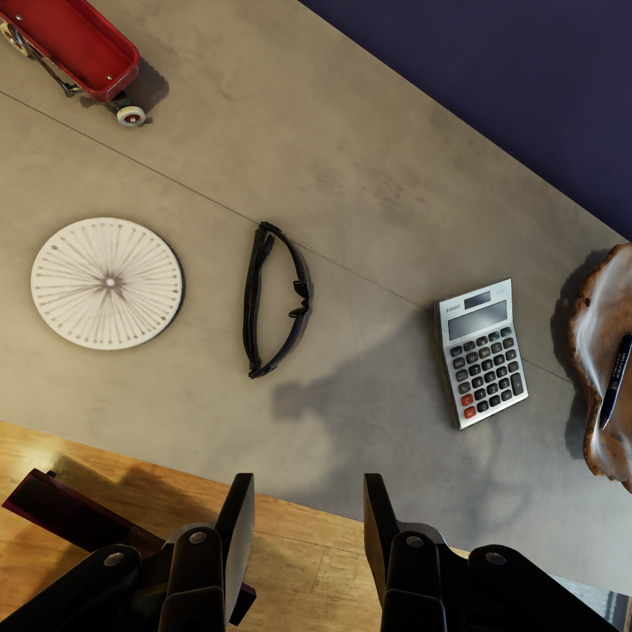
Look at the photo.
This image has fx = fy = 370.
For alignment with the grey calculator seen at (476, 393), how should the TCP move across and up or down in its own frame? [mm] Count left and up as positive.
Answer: [-172, -26]
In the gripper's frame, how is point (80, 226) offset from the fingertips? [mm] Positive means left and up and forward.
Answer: [178, 130, 147]
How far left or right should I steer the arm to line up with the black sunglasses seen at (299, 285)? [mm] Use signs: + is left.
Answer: 12
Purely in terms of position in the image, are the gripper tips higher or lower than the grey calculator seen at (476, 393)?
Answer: lower
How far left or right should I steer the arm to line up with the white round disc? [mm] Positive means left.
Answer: 162
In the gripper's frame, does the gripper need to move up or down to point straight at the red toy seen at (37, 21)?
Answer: up
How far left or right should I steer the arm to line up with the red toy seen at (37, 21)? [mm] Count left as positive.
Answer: 197
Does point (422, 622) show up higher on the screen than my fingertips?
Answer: no
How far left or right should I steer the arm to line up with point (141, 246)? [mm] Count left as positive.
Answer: 138
